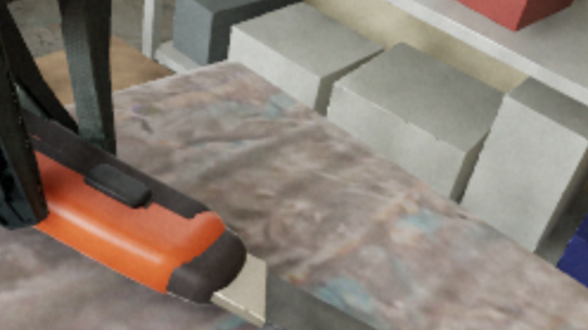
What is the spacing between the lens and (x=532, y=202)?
1.319m

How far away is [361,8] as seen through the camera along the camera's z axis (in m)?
1.827

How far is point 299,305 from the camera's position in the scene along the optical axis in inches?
8.37

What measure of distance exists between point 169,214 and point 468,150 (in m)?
1.199

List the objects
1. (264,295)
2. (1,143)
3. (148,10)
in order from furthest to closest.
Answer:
1. (148,10)
2. (264,295)
3. (1,143)

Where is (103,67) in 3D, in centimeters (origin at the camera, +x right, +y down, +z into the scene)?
(-5.7, -3.0, 22.1)

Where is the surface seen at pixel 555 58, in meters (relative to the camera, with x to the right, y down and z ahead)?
(0.449, -0.183, 1.160)

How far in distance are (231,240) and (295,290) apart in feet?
0.081

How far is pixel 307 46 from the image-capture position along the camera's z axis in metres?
1.644

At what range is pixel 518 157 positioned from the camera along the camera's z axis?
130.0 cm

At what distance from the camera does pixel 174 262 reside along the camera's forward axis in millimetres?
203

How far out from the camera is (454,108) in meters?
1.468

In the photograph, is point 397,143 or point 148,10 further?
point 148,10

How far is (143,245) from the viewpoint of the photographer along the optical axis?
0.204m

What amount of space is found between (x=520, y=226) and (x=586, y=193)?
33.9 cm

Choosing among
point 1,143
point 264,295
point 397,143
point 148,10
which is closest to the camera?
point 1,143

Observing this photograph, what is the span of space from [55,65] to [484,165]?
2.625ft

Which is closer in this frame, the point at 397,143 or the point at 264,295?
the point at 264,295

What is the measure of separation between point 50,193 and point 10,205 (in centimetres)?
1.1

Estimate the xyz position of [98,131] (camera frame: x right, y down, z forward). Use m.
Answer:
(-0.060, -0.010, 0.226)

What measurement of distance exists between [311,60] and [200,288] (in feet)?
4.663

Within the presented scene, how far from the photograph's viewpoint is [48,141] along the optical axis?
22.4cm
